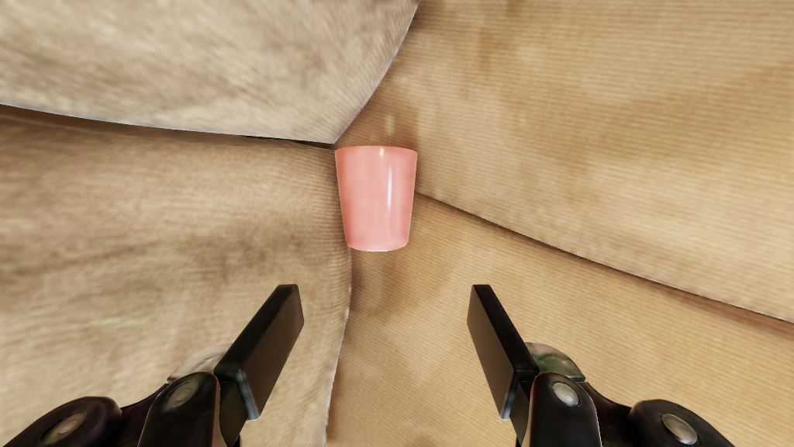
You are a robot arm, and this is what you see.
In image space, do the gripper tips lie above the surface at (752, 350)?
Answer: yes
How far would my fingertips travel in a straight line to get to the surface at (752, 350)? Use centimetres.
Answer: roughly 23.5 centimetres
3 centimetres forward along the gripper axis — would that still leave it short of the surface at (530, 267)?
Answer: yes
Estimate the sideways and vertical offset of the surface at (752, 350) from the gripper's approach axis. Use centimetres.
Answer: right 22.6 centimetres / down 6.0 centimetres
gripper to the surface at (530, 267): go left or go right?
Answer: right
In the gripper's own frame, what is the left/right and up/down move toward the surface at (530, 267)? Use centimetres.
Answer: right 11.2 centimetres / down 3.5 centimetres
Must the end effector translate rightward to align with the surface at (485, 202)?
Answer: yes
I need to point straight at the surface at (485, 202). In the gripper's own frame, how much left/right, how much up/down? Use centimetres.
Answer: right 7.6 centimetres / up 1.3 centimetres
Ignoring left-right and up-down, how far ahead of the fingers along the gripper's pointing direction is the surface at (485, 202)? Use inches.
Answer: roughly 3.7 inches
